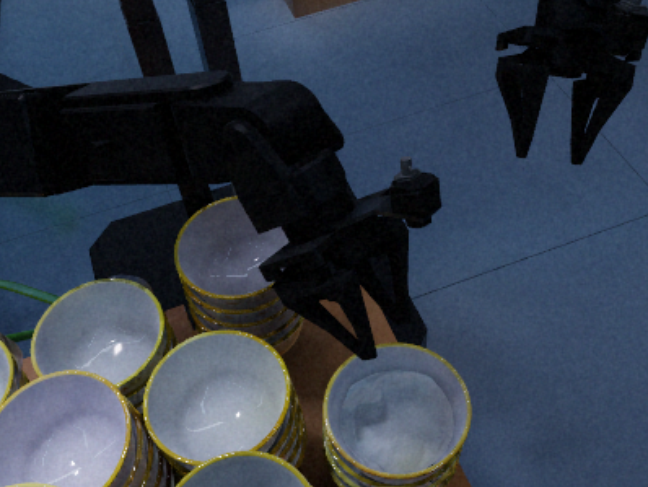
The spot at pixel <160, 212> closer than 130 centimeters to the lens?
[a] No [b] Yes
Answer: a
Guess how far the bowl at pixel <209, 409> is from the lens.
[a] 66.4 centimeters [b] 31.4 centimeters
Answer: a
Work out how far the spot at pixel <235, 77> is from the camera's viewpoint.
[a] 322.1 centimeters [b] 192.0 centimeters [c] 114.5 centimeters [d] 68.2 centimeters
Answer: c
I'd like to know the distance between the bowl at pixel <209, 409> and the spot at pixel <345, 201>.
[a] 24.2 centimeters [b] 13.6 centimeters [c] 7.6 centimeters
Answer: a
